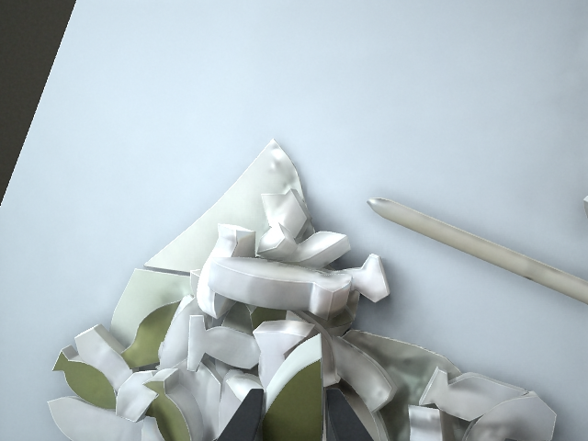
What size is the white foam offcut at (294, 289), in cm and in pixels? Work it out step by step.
Physical span ≈ 5.9 cm
Opposite edges: (208, 274), (347, 299)
Span in the image = √((347 - 208)² + (299 - 274)²) = 141 px
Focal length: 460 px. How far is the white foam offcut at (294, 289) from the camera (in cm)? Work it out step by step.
Depth = focal length · physical span / span in the image = 460 · 5.9 / 141 = 19.2 cm
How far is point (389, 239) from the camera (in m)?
0.219
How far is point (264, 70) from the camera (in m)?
0.234
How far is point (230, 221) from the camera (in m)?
0.232
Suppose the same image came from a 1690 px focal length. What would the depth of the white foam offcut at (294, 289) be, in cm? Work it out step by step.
Depth = focal length · physical span / span in the image = 1690 · 5.9 / 141 = 70.7 cm
